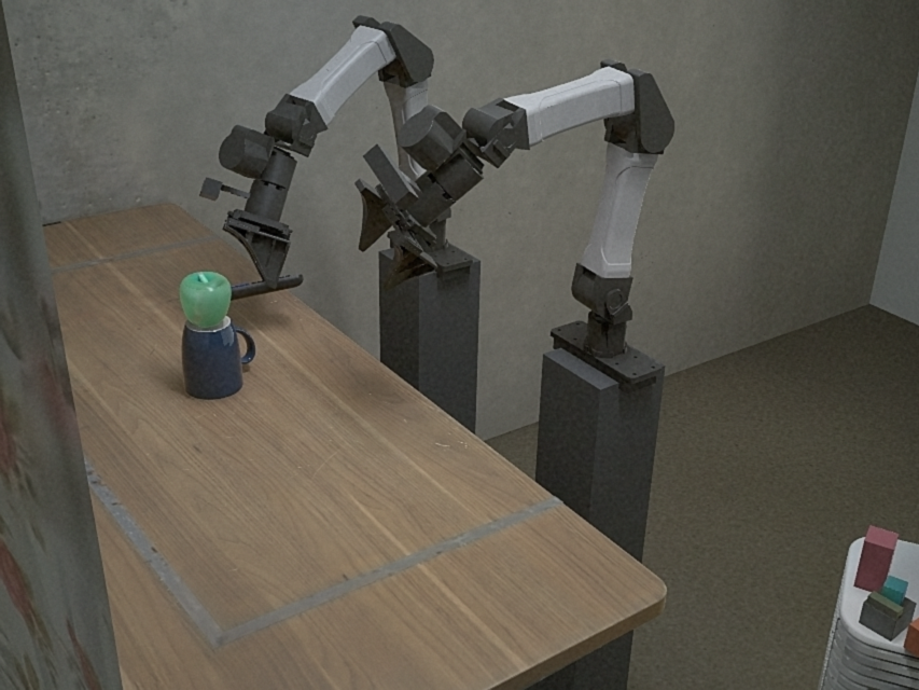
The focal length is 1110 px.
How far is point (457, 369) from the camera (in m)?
2.19
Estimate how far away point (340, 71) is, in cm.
177.0
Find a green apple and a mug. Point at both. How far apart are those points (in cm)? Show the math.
Green apple: pixel (209, 295), depth: about 153.4 cm
Mug: pixel (209, 381), depth: about 158.6 cm
Offset in the image plane: about 12.0 cm
Depth offset = 158.6 - 153.4 = 5.2 cm
Straight-line distance = sqrt(offset in the image plane^2 + depth offset^2) = sqrt(12.0^2 + 5.2^2) = 13.1 cm
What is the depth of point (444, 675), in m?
1.15
